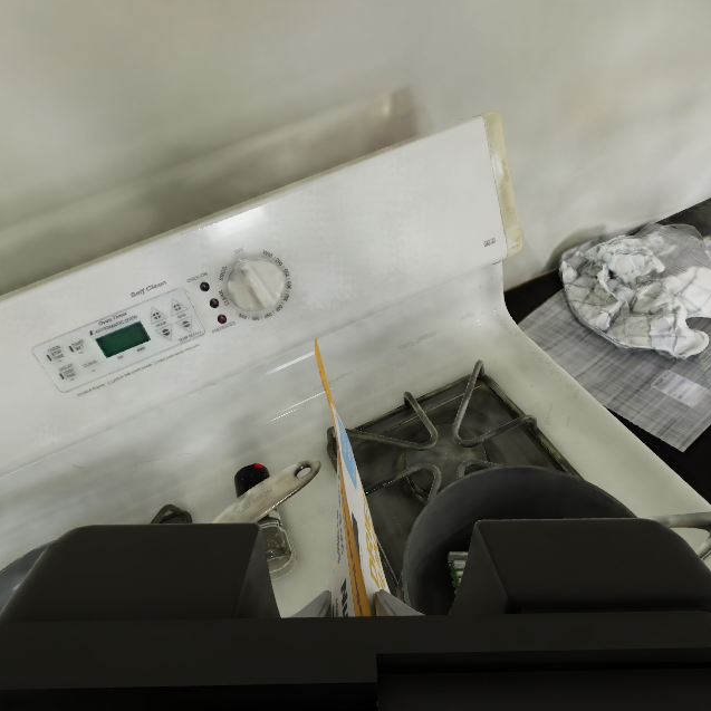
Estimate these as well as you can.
- Distance of the mango pack at (345, 577) relative to pixel (674, 566)?
- roughly 8.7 centimeters
- the depth at the oven knob at (258, 280)?
- roughly 46.9 centimeters
- Find the distance between the checked cloth at (615, 285) and the camera.
- roughly 88.0 centimeters
- How far is pixel (162, 6) from where the picture was taken?
- roughly 52.5 centimeters
